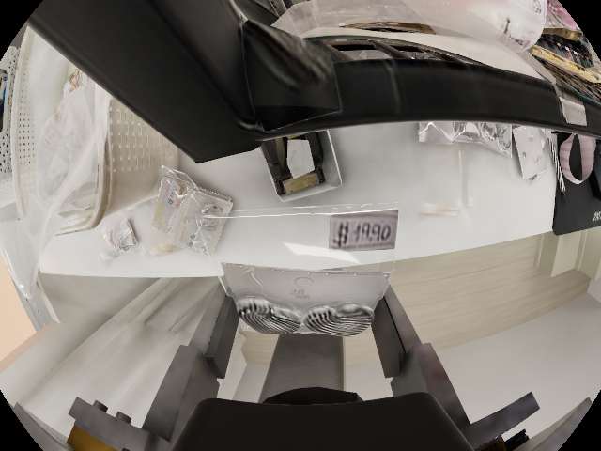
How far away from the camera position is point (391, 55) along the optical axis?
6.1 centimetres

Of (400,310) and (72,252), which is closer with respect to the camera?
(400,310)

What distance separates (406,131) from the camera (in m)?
0.19

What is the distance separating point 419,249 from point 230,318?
0.20 m

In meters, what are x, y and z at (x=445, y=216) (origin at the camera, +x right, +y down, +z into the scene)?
(0.143, -0.009, 0.202)

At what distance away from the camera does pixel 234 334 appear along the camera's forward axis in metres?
0.08

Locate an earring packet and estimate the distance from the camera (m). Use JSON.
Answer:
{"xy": [165, 200], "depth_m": 0.199}

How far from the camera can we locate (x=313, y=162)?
0.533 feet

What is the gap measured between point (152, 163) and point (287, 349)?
1.319 feet

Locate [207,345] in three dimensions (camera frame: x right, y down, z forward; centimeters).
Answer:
(-2.9, 3.7, 6.2)

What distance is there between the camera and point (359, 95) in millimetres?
38

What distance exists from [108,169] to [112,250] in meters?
0.23

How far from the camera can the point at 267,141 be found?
16.2 cm

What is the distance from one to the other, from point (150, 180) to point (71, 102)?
0.342ft

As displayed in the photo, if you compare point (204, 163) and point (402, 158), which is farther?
point (204, 163)

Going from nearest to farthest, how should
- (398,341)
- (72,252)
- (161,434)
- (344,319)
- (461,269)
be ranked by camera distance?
1. (161,434)
2. (398,341)
3. (344,319)
4. (72,252)
5. (461,269)

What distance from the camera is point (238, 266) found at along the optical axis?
73mm

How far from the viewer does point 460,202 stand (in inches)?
7.71
